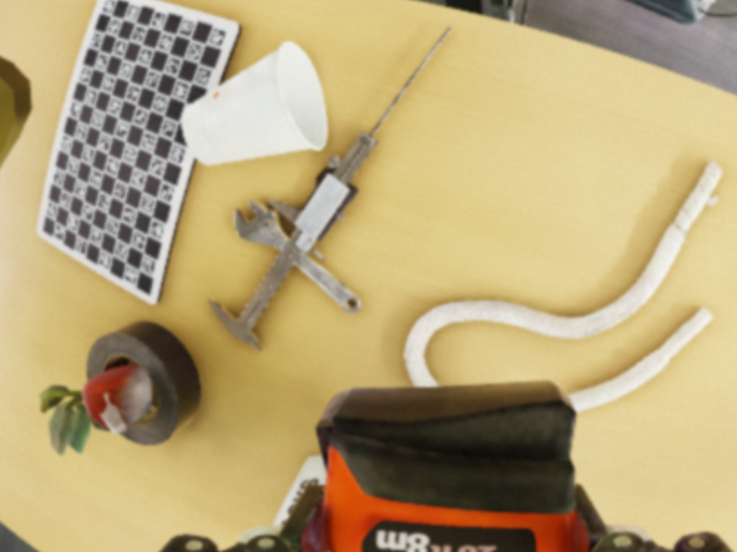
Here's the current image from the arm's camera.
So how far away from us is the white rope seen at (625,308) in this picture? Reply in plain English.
Its depth is about 41.0 cm.
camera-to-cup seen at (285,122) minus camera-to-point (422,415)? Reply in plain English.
That's about 24.1 cm.
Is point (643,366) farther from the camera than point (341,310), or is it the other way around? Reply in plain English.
Looks like point (341,310).
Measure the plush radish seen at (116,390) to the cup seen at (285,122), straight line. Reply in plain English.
Estimated: 30.0 cm.
